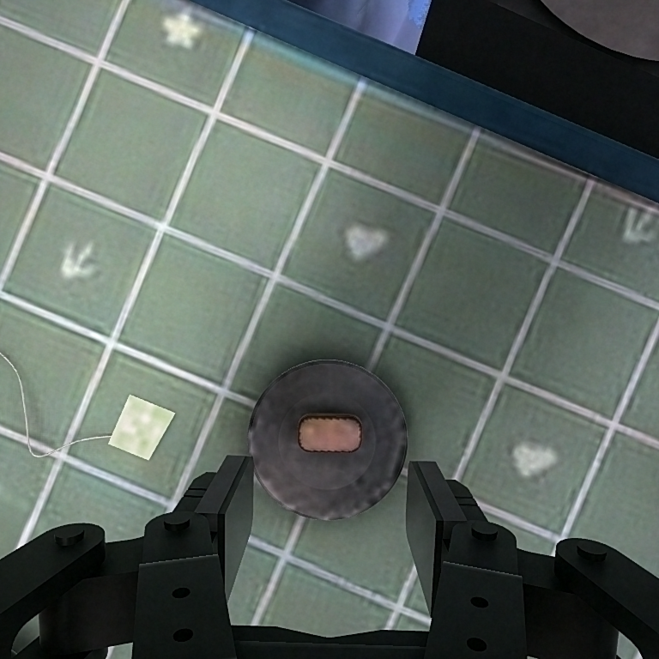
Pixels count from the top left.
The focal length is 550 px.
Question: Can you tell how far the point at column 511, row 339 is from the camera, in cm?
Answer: 21.7 cm.

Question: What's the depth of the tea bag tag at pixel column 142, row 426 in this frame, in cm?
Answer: 21.6 cm.

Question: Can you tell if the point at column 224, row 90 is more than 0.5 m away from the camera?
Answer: Nope.

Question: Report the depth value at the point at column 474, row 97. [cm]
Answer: 21.8 cm.

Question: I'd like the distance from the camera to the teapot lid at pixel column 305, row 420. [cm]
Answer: 19.4 cm.

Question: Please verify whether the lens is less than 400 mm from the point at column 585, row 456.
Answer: Yep.

